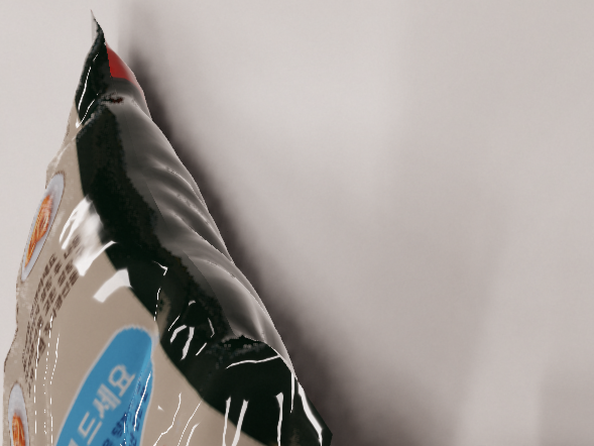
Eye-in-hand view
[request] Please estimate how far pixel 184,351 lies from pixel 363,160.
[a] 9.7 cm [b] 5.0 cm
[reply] b
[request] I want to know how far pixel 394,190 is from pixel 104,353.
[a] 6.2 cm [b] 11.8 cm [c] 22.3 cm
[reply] a
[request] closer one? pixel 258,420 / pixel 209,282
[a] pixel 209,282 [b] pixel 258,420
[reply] b
